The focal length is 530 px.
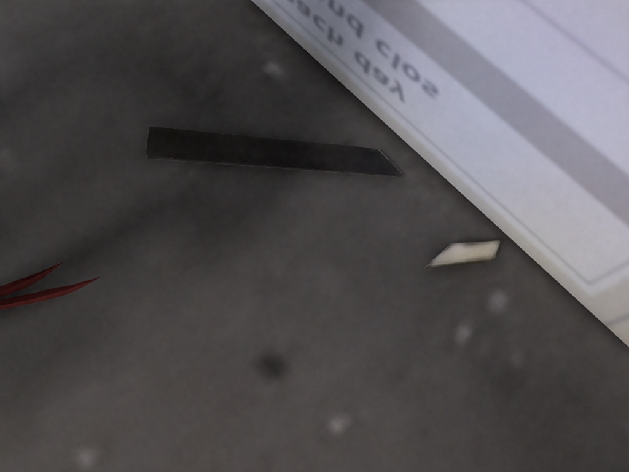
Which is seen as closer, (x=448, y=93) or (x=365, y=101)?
(x=448, y=93)

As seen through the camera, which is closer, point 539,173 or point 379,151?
point 539,173

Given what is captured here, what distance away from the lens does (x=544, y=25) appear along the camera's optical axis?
14.9 centimetres

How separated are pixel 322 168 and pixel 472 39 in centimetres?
7.7

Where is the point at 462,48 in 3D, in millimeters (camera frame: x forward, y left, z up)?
(176, -49, 62)

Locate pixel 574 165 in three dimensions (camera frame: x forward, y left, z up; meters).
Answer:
(0.171, -0.083, 0.023)

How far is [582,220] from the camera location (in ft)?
0.599

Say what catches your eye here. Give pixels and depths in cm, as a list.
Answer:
- paper scrap (486,249): 21.1 cm
- small dark strip (315,153): 22.2 cm

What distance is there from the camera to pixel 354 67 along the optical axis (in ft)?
0.737

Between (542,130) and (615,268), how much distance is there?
0.185 ft

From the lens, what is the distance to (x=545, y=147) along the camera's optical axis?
175mm

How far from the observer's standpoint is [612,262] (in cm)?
18.4

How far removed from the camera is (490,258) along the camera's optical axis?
0.209 meters

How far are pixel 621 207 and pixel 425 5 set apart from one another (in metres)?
0.090

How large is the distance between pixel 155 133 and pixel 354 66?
0.087 meters

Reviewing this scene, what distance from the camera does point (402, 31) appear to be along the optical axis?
191 mm

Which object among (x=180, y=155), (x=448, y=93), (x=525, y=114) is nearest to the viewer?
(x=525, y=114)

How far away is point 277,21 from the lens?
0.808 ft
